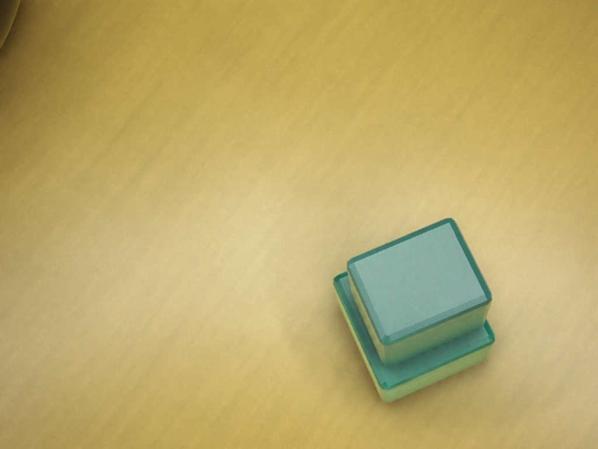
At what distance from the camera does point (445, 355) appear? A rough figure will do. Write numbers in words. twenty-seven centimetres
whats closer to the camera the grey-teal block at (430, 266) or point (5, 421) the grey-teal block at (430, 266)
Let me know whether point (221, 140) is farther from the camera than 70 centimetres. no
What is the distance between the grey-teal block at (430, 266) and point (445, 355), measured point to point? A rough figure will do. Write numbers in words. four centimetres
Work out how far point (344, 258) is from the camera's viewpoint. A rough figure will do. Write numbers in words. thirty-one centimetres
